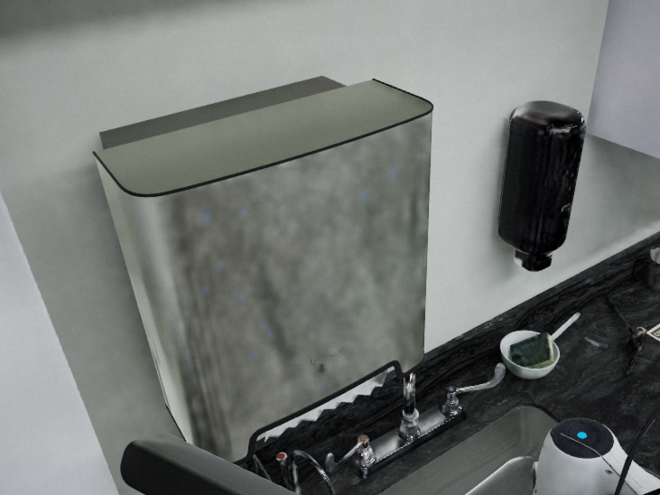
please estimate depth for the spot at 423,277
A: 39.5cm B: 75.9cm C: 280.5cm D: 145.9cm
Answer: B
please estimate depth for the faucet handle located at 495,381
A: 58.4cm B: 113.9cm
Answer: B
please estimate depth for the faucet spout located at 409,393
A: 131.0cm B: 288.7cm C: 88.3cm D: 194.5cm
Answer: C
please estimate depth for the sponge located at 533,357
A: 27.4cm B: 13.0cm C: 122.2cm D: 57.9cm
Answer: C
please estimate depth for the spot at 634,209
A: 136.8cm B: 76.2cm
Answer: A
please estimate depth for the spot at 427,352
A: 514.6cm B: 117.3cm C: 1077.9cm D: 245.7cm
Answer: B
